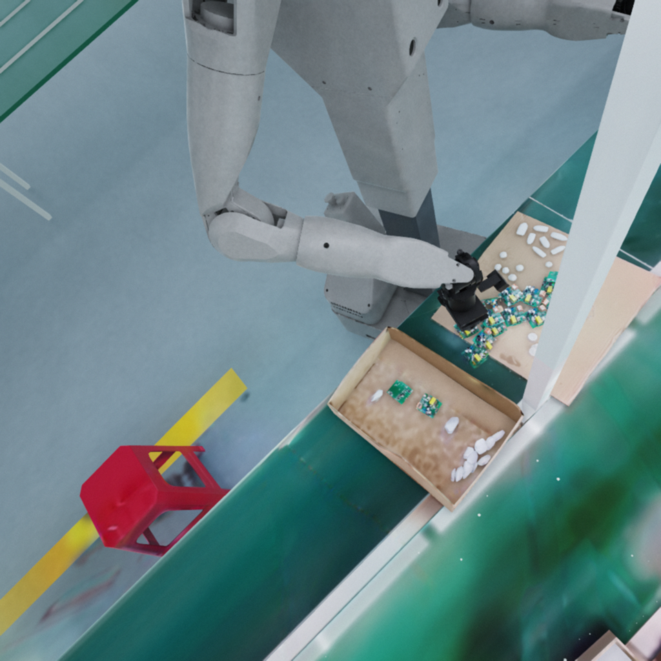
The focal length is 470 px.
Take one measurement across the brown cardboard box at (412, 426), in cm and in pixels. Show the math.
Real size ≈ 26.4 cm
Opposite edges: (388, 458), (458, 367)
Apparent size = √((458 - 388)² + (458 - 367)²) = 115 px
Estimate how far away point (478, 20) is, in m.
1.01
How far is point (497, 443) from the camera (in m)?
1.05
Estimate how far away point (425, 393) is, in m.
1.13
